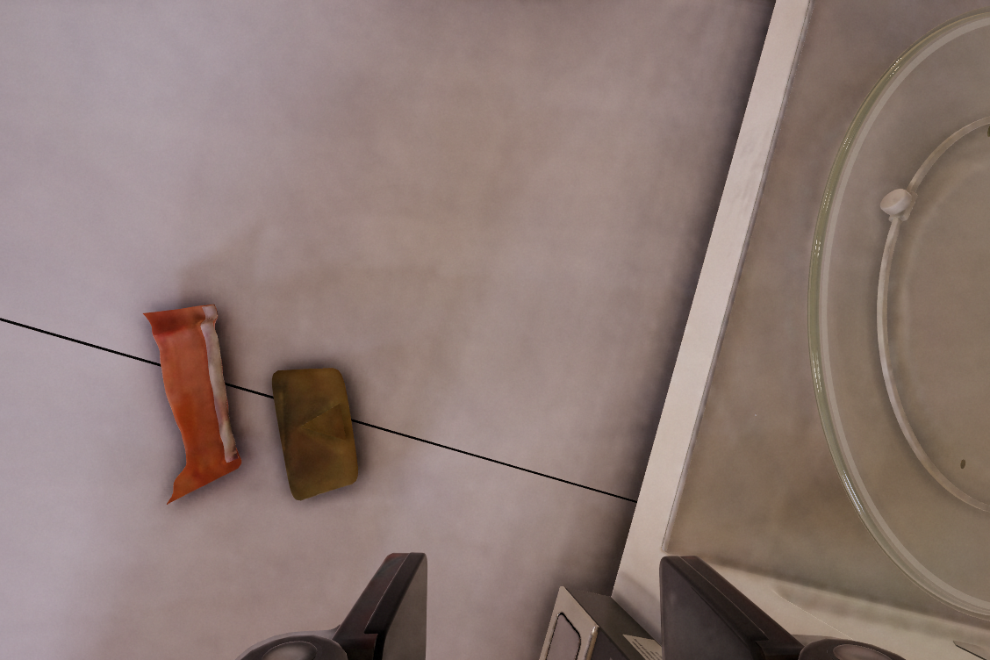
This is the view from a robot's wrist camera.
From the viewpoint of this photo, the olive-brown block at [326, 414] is 0.26m away.
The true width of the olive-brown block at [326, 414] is 0.04m.
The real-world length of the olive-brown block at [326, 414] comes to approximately 0.06m.
